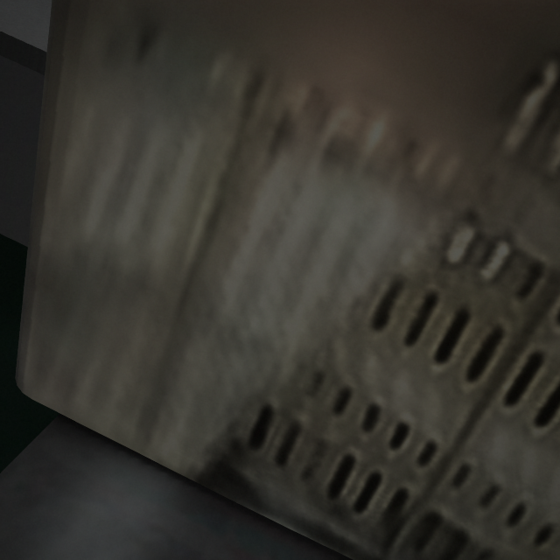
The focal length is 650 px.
Depth estimate for the surface at (539, 385), please. Reply in plain English. -> The camera is separated from the surface at (539, 385) by 24.3 cm.
Tell me the distance between the surface at (539, 385) and the surface at (235, 94). Reply in plain English. -> Measured in 3D, the distance from the surface at (539, 385) to the surface at (235, 94) is 15.5 cm.
From the surface at (298, 178), how far is the surface at (327, 187)? Reply in plain English. -> The direct distance between the surface at (298, 178) and the surface at (327, 187) works out to 1.1 cm.
I want the one farther from the camera, the surface at (332, 476) or the surface at (327, 187). Reply in plain English. -> Checking the surface at (332, 476) against the surface at (327, 187), the farther from the camera turns out to be the surface at (332, 476).
Find the distance between the surface at (235, 94) and the camera. Reply in plain English. -> Looking through the camera, the surface at (235, 94) is about 22.8 cm away.
